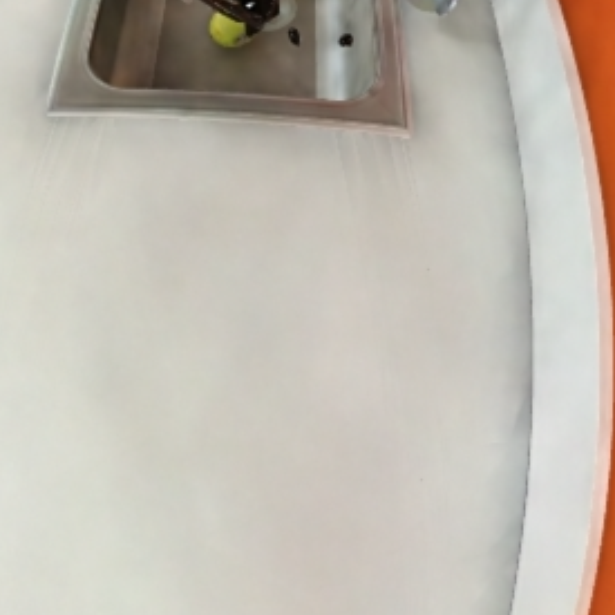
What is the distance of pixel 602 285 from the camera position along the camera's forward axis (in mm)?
386

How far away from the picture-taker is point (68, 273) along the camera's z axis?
42.2cm

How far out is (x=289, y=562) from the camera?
1.391 feet

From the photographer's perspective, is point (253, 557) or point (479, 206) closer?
point (253, 557)

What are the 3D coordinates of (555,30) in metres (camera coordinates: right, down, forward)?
(0.249, -0.260, 0.414)

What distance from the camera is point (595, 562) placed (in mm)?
360

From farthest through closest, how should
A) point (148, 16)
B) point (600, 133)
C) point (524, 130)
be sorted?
point (148, 16)
point (524, 130)
point (600, 133)

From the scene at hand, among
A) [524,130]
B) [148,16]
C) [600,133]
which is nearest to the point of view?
[600,133]

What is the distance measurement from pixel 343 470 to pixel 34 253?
1.102 feet

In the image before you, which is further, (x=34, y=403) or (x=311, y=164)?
(x=311, y=164)

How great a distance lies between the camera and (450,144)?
1.614ft

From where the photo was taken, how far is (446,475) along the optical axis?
454mm

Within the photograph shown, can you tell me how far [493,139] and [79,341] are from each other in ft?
1.48

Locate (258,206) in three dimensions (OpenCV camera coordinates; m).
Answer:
(-0.044, -0.090, 0.455)

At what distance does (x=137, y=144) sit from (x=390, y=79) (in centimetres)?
26.2

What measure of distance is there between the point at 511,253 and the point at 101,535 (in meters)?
0.46

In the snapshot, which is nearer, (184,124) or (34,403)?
(34,403)

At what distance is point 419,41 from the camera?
503mm

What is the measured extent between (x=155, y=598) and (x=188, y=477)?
12.2 cm

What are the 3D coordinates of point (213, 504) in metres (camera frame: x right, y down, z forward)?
(-0.077, 0.171, 0.420)

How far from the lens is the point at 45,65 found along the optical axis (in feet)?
1.44

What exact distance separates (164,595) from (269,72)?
0.59 m

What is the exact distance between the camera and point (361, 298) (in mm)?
460
